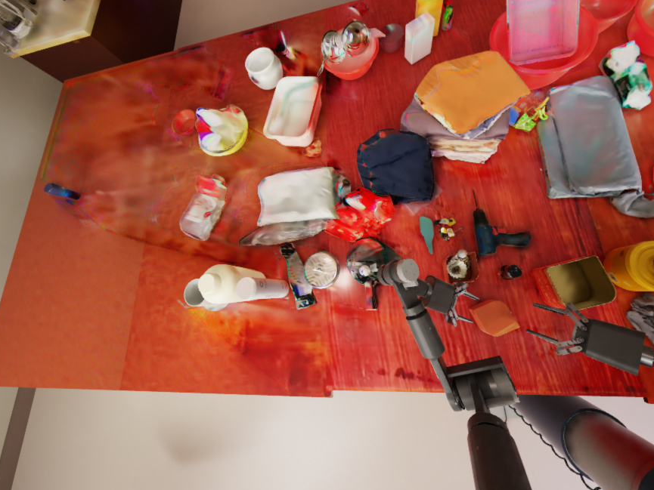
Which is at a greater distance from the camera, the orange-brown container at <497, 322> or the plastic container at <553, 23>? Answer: The plastic container, I'd say.
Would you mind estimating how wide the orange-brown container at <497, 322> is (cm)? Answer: Probably around 10.4 centimetres.
